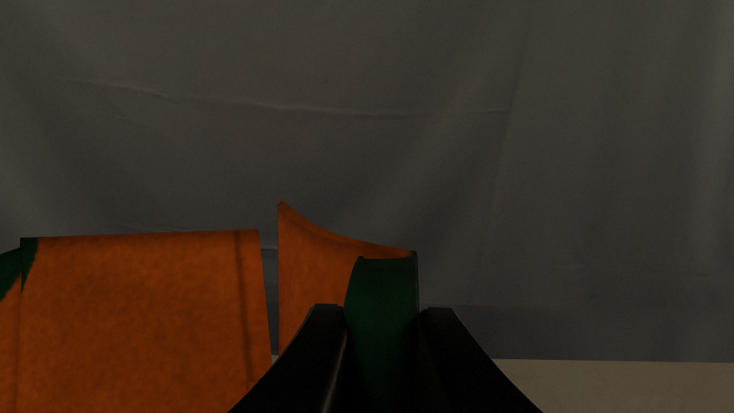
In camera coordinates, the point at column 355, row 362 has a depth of 11 centimetres.
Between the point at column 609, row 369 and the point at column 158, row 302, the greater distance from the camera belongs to the point at column 609, row 369.
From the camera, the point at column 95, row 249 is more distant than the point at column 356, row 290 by 11 centimetres.
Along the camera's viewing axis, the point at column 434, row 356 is 10 centimetres out.
